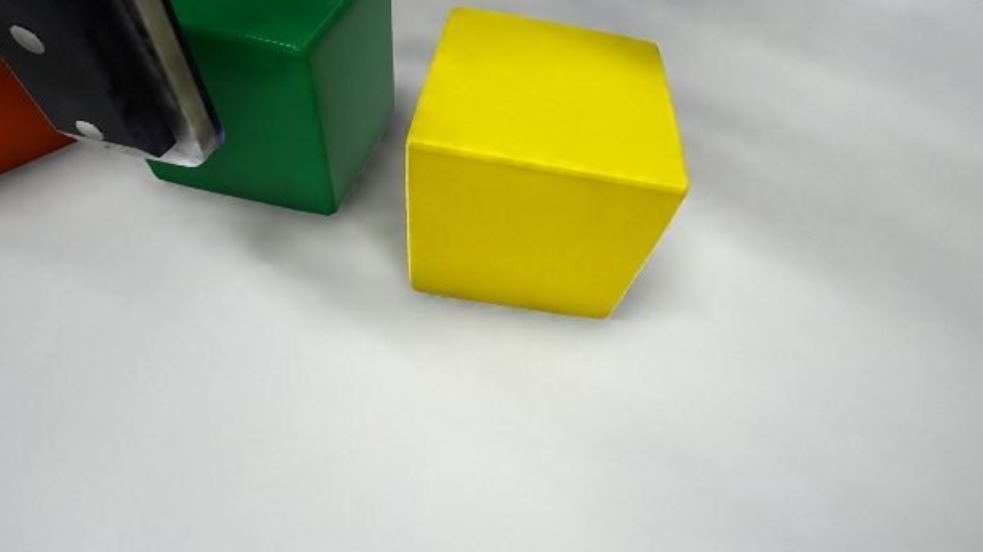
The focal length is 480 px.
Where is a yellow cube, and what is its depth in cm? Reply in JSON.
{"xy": [547, 107], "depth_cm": 9.0}
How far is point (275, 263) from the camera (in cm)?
11.6
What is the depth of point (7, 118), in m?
0.115
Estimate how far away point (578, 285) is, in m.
0.106
